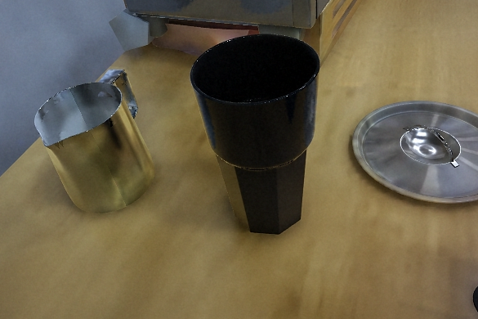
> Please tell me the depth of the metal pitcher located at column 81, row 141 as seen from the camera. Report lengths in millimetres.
About 292 mm
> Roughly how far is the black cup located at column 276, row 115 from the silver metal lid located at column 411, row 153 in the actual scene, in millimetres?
About 178 mm
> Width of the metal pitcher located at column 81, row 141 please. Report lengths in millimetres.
About 70 mm
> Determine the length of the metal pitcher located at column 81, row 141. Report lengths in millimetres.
About 110 mm
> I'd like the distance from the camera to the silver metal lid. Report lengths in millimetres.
About 335 mm
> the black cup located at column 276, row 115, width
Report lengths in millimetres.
About 66 mm
